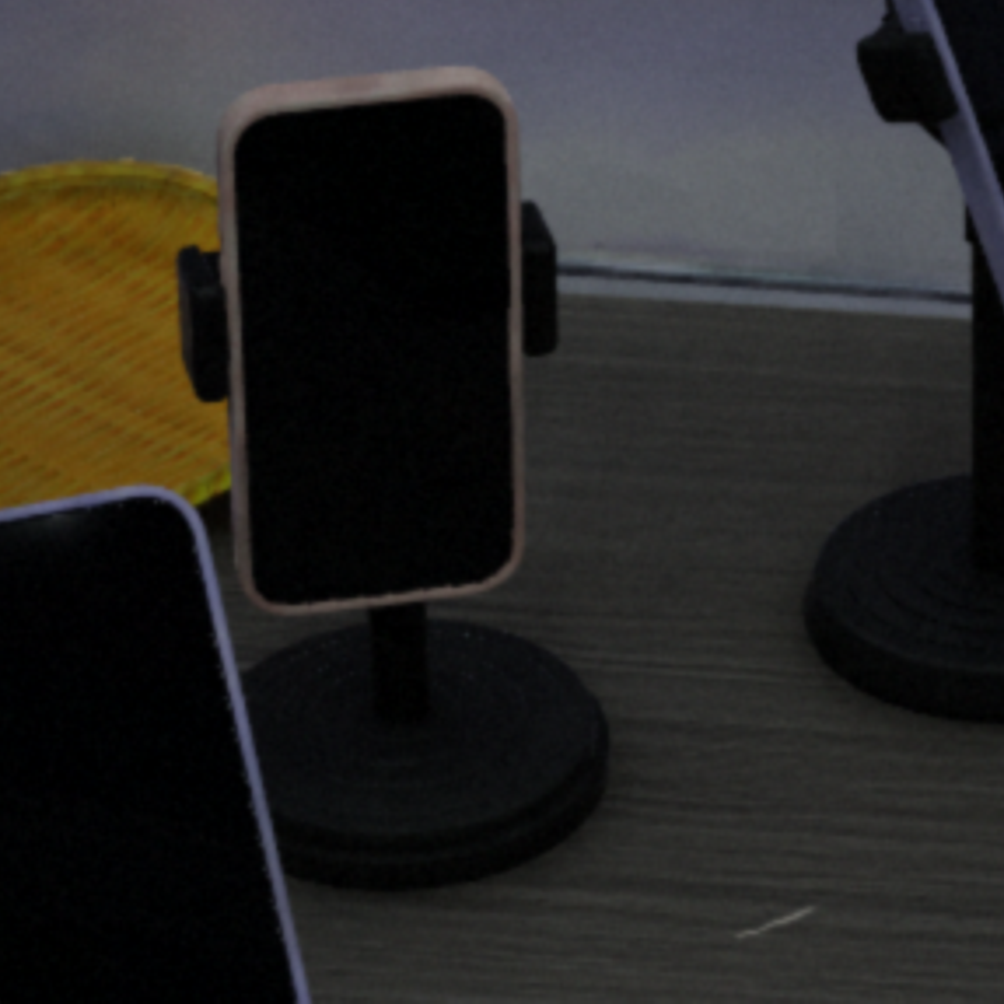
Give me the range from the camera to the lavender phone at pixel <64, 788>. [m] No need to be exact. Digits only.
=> 1.3
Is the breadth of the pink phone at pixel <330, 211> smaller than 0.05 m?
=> No.
